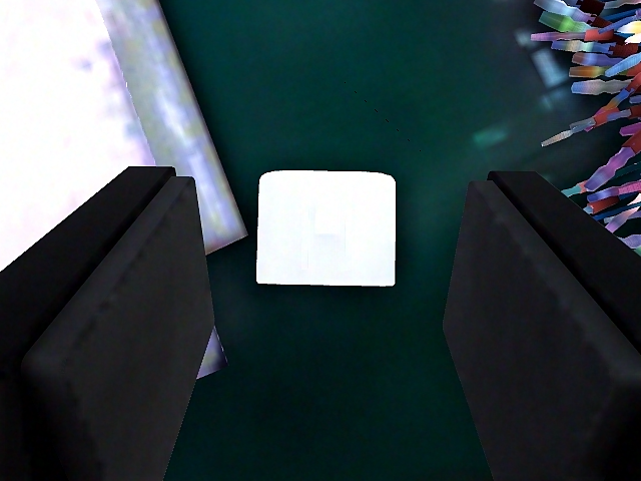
Relative to the camera, the white plastic block at (342, 222) sits at a depth of 8.9 cm.
The surface at (227, 236) is at a depth of 10.1 cm.
The direct distance between the surface at (218, 239) and the white plastic block at (342, 222) works out to 2.9 cm.
From the viewpoint of this photo, the surface at (218, 239) is 10.0 cm away.
The surface at (227, 236) and the surface at (104, 93) are 3.9 cm apart.
The surface at (463, 288) sits 6.4 cm from the camera.
